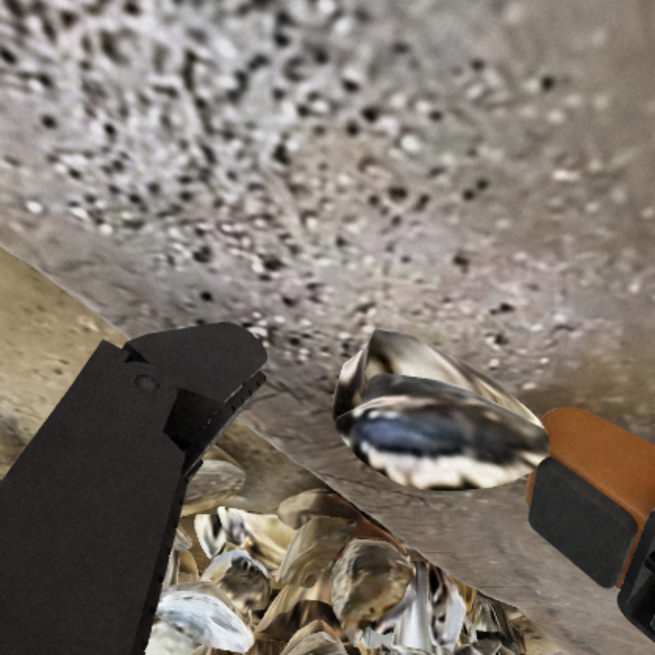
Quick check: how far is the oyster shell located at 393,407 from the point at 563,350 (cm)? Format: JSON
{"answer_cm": 4.0}
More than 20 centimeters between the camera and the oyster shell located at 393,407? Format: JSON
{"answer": false}
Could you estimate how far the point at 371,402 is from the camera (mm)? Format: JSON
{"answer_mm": 115}
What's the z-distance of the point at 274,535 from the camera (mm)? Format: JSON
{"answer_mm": 263}
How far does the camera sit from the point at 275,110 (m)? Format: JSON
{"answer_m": 0.091}
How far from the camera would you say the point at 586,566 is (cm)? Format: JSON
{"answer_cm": 11.1}
